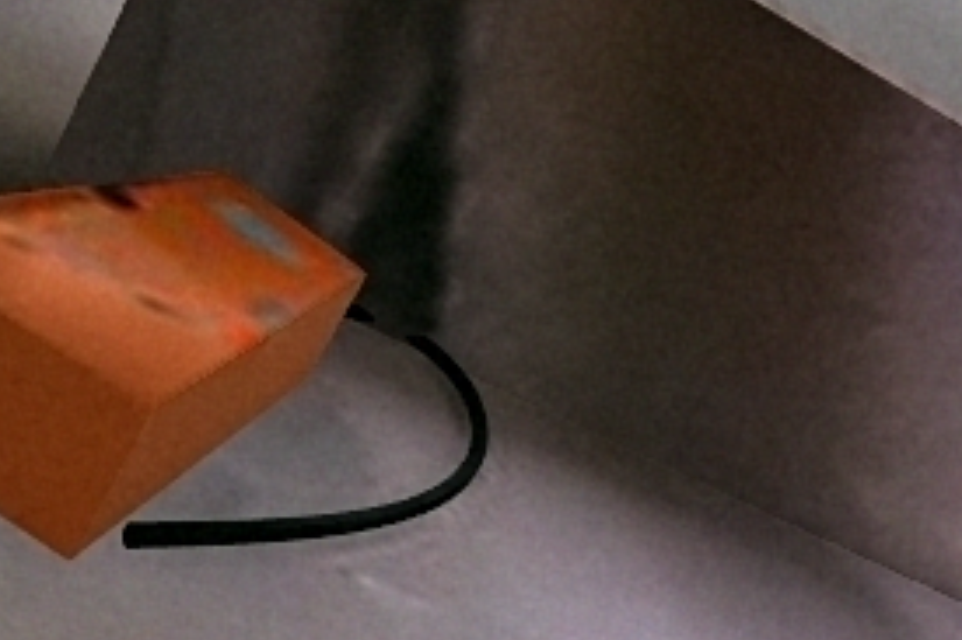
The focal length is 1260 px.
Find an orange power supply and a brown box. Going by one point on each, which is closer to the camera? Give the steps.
Orange power supply: at (194, 288), depth ≈ 39.8 cm
Brown box: at (676, 306), depth ≈ 59.1 cm
Compare the depths: 39.8 < 59.1
Closer to the camera: orange power supply
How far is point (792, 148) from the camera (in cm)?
57.0
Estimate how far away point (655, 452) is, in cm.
61.7
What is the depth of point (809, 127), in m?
0.57
